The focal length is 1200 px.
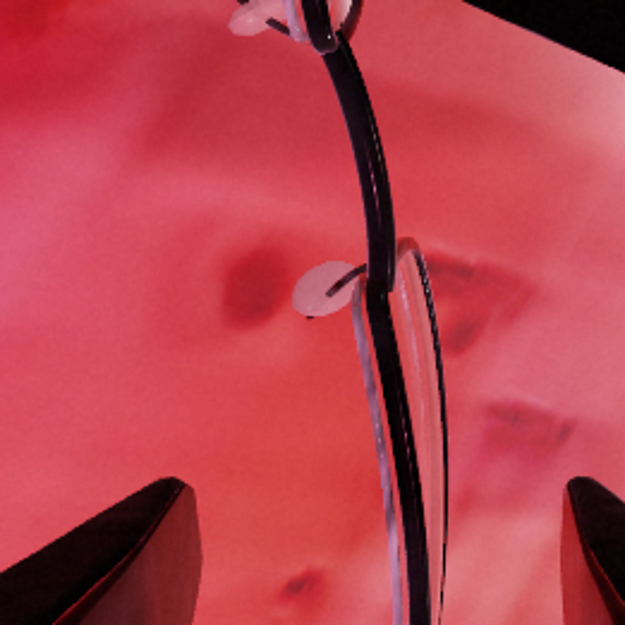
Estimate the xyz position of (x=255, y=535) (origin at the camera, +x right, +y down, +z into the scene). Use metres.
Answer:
(-0.017, 0.069, 0.388)

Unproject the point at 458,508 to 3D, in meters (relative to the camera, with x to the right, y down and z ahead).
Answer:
(0.048, 0.064, 0.400)

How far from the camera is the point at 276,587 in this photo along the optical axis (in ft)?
1.341

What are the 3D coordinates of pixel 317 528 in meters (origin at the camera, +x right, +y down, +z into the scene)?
(0.002, 0.068, 0.392)

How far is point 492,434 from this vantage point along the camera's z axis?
0.378 metres

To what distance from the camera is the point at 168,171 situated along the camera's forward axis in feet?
0.946

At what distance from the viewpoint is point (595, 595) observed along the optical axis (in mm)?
76

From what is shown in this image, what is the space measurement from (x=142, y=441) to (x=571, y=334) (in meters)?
0.127

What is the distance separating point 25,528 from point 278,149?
0.473 feet

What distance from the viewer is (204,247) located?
0.306m

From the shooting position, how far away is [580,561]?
8.1cm

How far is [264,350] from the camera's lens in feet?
1.097

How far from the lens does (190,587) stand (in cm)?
9.9

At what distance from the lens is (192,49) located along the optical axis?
0.267 meters
